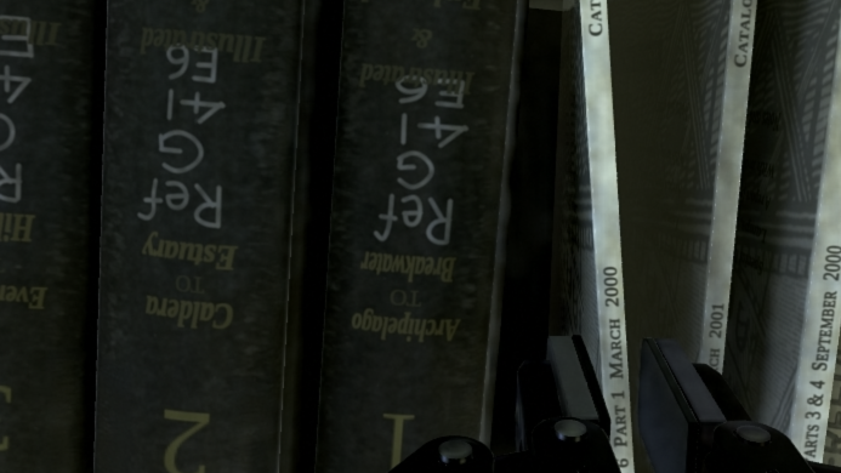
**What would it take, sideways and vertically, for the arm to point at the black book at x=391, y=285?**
left 4.7 cm, up 1.7 cm

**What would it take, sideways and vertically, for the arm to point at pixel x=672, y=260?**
right 2.5 cm, up 1.2 cm

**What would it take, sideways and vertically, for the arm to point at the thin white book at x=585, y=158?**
left 0.2 cm, up 4.3 cm

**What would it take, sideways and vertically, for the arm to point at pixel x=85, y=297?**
left 11.8 cm, up 1.3 cm

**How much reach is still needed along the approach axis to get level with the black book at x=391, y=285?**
around 1.1 cm

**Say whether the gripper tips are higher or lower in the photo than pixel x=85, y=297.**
lower

